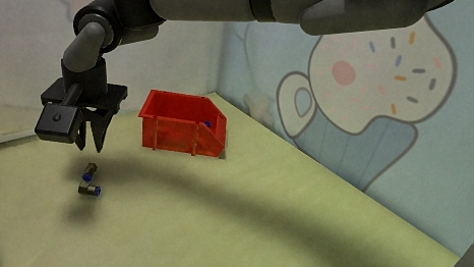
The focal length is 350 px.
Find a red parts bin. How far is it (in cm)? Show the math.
Position in the image: (173, 116)
Opposite edges: (142, 118), (225, 129)
Size in the image = √((225 - 142)² + (129 - 118)²) = 84 px
Actual size ≈ 16.3 cm
Depth = focal length · actual size / size in the image = 350 · 16.3 / 84 = 67.9 cm
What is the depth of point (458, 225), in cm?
51.0
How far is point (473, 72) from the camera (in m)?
0.456
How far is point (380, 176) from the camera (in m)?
0.591
